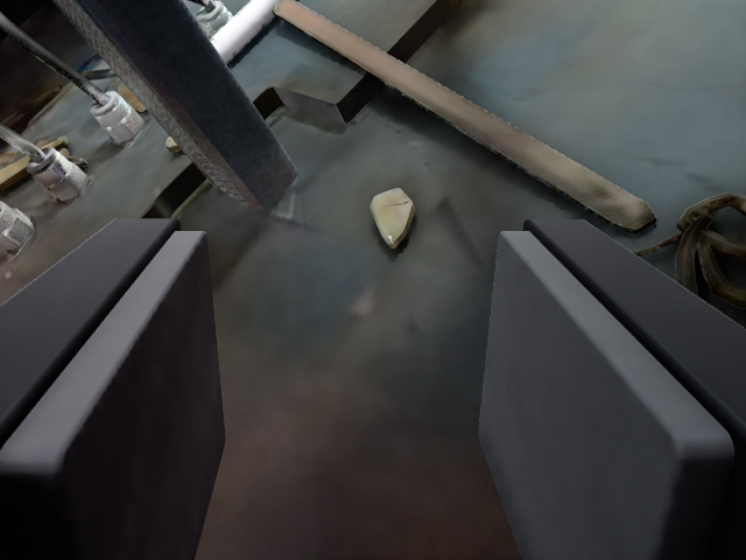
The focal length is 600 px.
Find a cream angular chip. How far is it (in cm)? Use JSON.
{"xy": [391, 209], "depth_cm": 23.4}
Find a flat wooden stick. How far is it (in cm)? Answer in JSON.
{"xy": [598, 200], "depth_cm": 20.6}
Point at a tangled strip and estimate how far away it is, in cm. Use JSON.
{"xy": [694, 219], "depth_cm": 18.7}
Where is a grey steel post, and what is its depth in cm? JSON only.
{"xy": [211, 93], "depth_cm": 23.1}
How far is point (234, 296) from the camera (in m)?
0.250
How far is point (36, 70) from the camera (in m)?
0.429
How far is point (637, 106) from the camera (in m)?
0.228
